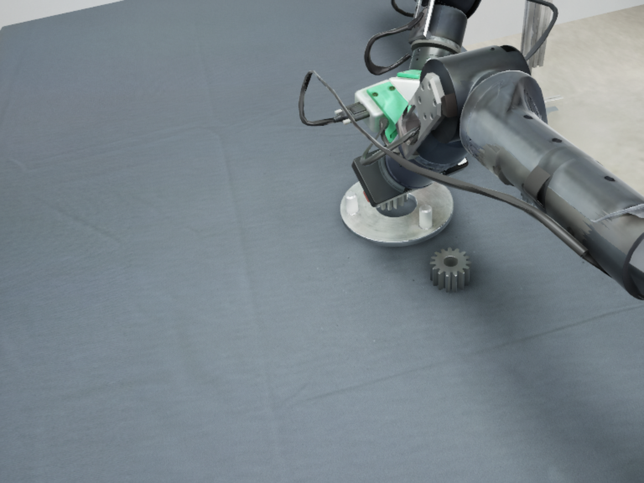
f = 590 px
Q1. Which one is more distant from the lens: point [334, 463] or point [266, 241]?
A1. point [266, 241]

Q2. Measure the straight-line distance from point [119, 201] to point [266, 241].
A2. 0.241 m

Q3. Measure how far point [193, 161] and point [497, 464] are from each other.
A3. 0.591 m

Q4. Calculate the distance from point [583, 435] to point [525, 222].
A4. 0.267 m

